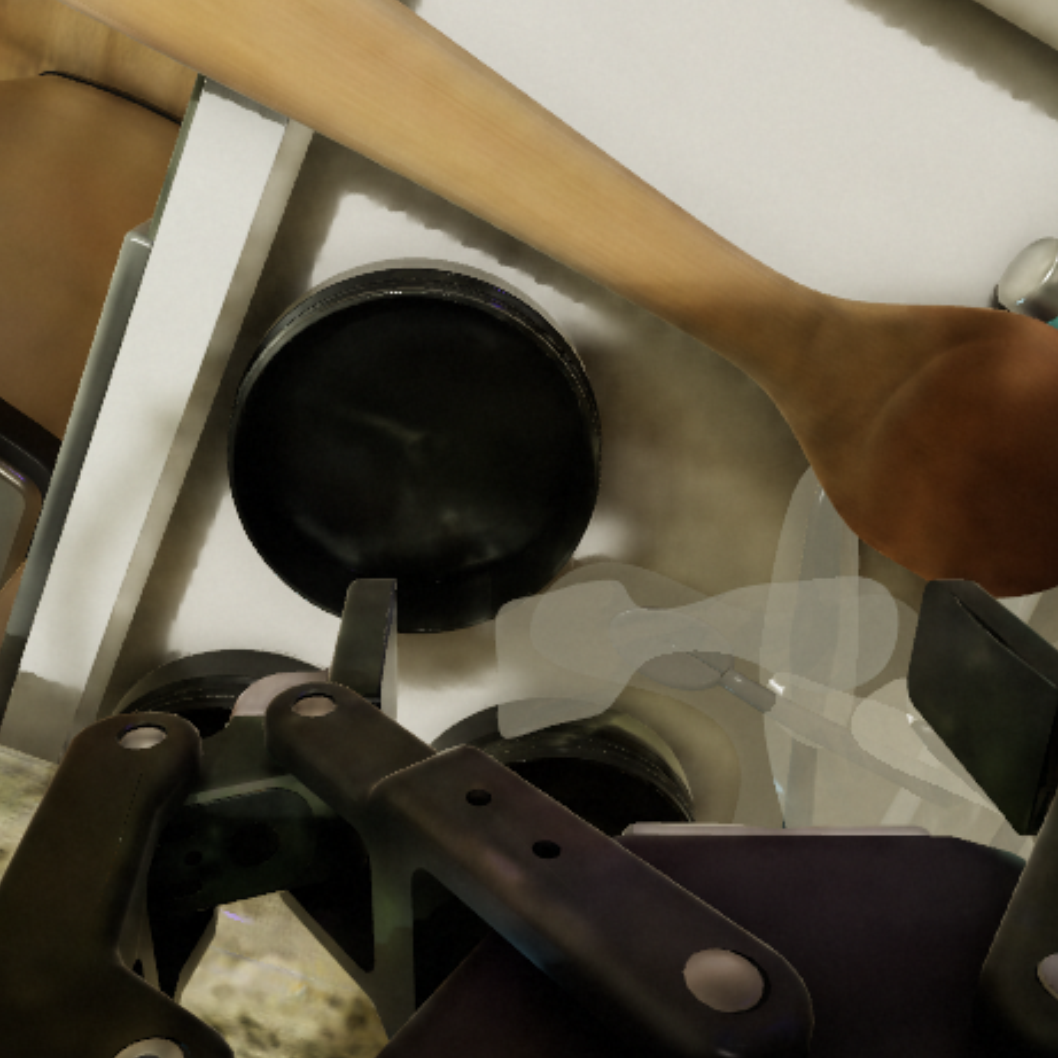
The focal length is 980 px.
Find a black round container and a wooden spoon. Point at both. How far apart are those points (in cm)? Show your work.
Black round container: at (386, 389), depth: about 25.5 cm
Wooden spoon: at (921, 411), depth: about 24.3 cm
Gap across the image: about 13.4 cm
Depth gap = 25.5 - 24.3 = 1.2 cm
Distance = sqrt(gap across the image^2 + depth gap^2) = sqrt(13.4^2 + 1.2^2) = 13.5 cm
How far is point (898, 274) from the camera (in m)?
0.243
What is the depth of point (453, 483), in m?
0.267
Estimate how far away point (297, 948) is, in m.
0.190
